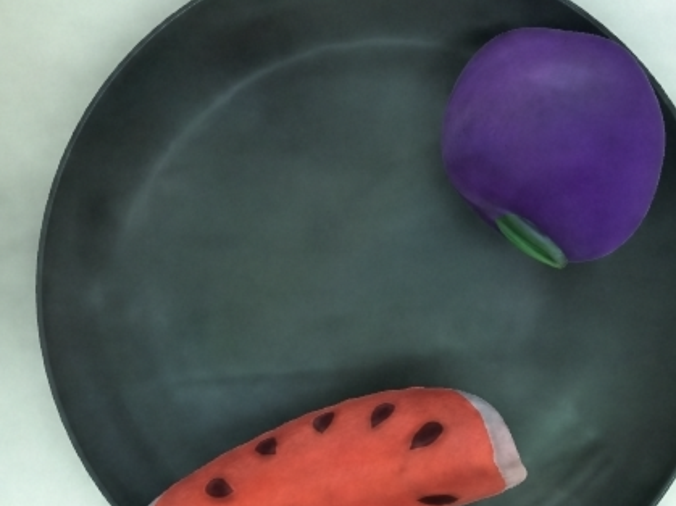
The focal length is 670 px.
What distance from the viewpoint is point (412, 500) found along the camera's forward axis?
213 millimetres

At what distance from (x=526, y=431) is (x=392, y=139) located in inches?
5.09

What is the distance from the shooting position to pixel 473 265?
26.6 cm

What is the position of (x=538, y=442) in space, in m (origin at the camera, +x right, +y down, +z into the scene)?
(0.082, 0.076, 0.253)

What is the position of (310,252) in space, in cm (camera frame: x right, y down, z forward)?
(-0.8, 0.1, 27.8)

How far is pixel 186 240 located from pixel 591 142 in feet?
0.54

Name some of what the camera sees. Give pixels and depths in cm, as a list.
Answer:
- purple plush eggplant [539, 126]: 20.1 cm
- watermelon slice [326, 495]: 21.7 cm

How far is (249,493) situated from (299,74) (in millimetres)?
163

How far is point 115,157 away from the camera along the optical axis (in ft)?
0.92

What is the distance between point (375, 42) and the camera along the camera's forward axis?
10.98 inches

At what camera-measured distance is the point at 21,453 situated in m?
0.30

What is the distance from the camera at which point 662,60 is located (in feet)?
0.88

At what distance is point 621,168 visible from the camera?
20.6cm

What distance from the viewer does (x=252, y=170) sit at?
286 millimetres
